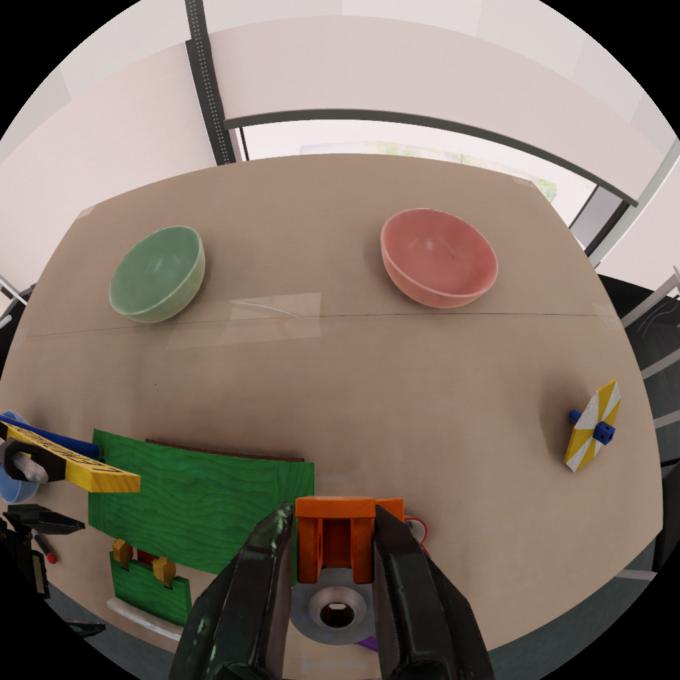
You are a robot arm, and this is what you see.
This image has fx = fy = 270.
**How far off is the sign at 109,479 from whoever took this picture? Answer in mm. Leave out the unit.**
59

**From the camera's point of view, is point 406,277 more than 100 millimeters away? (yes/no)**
yes

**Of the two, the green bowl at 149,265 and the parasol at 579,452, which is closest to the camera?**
parasol

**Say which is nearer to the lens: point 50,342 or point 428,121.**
point 50,342

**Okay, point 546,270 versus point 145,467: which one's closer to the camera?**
point 145,467

